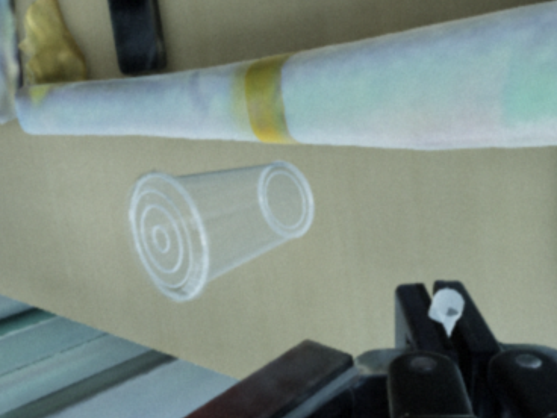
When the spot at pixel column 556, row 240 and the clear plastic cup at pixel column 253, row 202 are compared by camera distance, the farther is the clear plastic cup at pixel column 253, row 202.
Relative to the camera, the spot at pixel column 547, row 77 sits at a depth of 31 cm.
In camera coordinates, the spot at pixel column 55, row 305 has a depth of 101 cm.
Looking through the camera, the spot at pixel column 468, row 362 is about 13 cm away.
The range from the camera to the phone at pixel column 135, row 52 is 69 cm.
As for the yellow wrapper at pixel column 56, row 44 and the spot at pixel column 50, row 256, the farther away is the spot at pixel column 50, row 256.
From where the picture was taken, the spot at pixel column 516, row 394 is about 11 cm away.
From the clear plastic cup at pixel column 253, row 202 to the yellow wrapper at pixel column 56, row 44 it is 38 cm.
